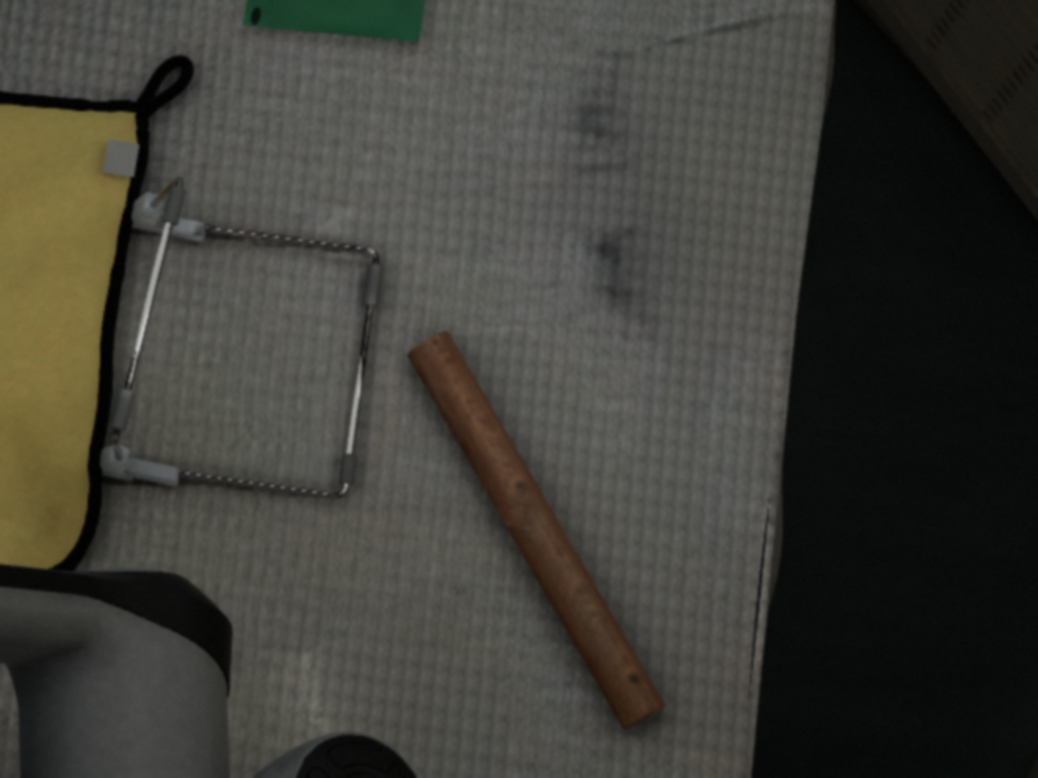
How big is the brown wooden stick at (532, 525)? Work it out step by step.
Real span ~ 23.6 cm
Edge pixels: (425, 341), (645, 719)
Span in pixels = sqrt((645 - 425)**2 + (719 - 341)**2) = 437 px
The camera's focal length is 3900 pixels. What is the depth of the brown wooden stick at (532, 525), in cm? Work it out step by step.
Depth = focal length * real span / span in pixels = 3900 * 23.6 / 437 = 210.6 cm
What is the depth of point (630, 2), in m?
2.197
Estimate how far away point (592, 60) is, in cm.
218.8
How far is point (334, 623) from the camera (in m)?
2.106
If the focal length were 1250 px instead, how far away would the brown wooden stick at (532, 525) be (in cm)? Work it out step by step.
Depth = focal length * real span / span in pixels = 1250 * 23.6 / 437 = 67.5 cm
